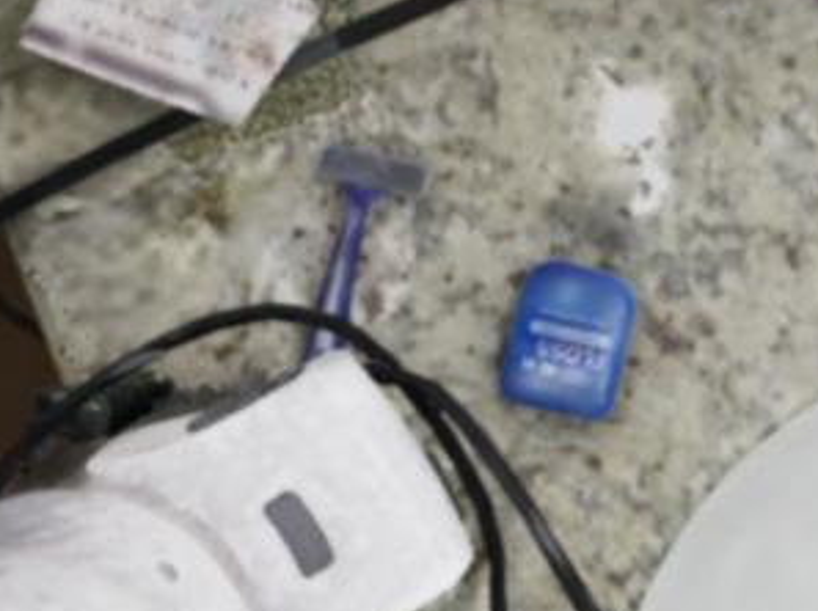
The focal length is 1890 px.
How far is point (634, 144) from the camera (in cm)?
69.6
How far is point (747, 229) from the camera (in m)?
0.69
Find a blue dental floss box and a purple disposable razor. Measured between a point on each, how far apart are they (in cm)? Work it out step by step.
Blue dental floss box: pixel (585, 359), depth ≈ 67.0 cm
Purple disposable razor: pixel (373, 180), depth ≈ 68.8 cm
Gap across the image ≈ 10.0 cm
Depth gap = 68.8 − 67.0 = 1.8 cm
Total distance = √(gap across the image² + depth gap²) = √(10.0² + 1.8²) = 10.2 cm
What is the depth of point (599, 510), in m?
0.68
